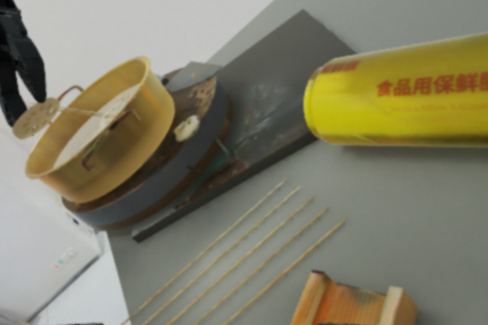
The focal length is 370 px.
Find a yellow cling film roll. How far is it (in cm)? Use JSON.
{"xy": [427, 94], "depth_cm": 34.6}
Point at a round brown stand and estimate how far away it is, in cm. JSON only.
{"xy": [194, 153], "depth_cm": 60.7}
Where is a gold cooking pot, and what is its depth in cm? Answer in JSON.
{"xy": [145, 116], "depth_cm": 61.0}
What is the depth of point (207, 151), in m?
0.62
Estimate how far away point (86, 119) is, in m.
0.83
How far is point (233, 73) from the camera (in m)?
0.80
